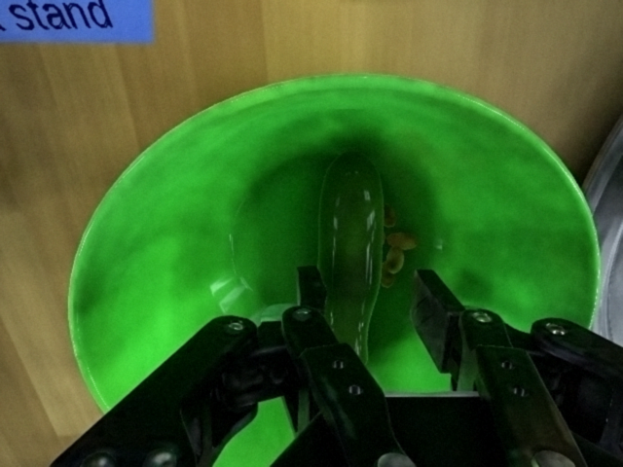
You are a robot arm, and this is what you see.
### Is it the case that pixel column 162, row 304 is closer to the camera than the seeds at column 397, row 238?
Yes.

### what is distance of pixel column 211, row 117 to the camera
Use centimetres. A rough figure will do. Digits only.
10

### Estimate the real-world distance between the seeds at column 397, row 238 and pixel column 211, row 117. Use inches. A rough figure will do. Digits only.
4

